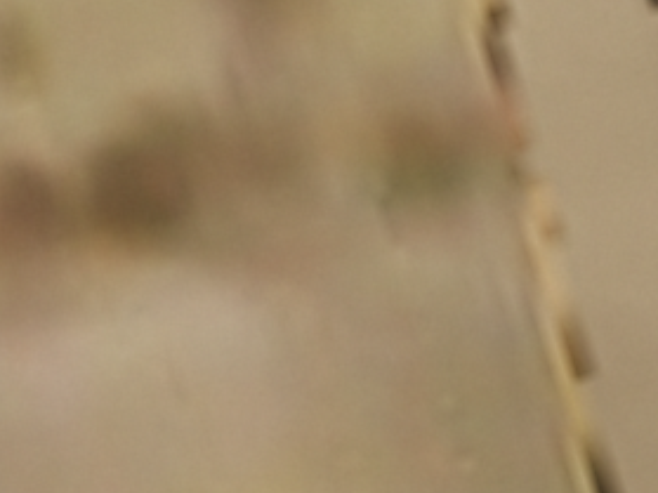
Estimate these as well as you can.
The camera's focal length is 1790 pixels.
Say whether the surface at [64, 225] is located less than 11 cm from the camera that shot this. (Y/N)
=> N
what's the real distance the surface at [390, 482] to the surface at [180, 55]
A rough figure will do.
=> around 5 cm
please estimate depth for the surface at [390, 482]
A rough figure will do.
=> around 17 cm
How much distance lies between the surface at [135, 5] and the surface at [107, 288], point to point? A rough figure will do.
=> around 3 cm
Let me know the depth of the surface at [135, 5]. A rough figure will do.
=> around 17 cm
